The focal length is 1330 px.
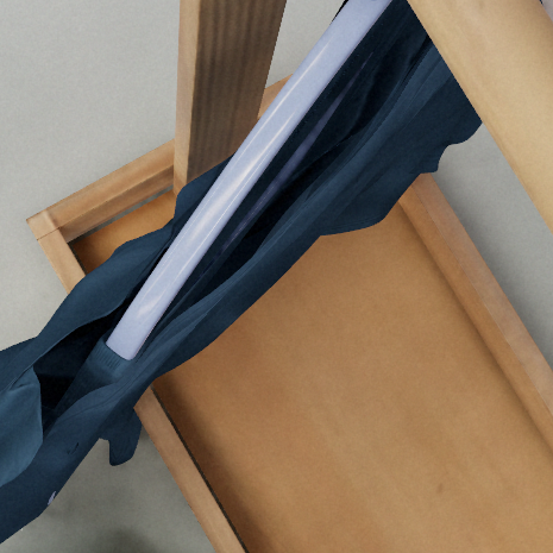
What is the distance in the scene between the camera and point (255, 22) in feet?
1.916

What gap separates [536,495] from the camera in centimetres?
87.7

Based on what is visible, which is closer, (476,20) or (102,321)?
(476,20)

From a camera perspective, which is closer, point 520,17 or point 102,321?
point 520,17

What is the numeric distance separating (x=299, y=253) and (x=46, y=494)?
9.41 inches

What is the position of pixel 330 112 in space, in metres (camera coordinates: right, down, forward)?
(0.021, -0.064, 0.522)

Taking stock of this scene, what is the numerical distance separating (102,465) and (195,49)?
0.375m

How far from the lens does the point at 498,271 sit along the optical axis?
90.3 cm

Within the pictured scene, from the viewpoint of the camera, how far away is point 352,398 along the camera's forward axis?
2.886ft

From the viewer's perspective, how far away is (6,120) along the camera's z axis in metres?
0.899

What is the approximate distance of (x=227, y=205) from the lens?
16.52 inches

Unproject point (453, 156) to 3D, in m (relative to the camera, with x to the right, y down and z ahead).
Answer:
(0.121, -0.082, 0.914)

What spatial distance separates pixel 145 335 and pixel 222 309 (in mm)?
169

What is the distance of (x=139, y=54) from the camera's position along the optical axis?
2.992 feet

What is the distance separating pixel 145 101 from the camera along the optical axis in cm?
90.7

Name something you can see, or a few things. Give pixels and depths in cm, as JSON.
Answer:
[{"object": "light blue hanger", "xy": [261, 150], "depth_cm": 41.4}]

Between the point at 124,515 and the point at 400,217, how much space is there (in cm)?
27.0
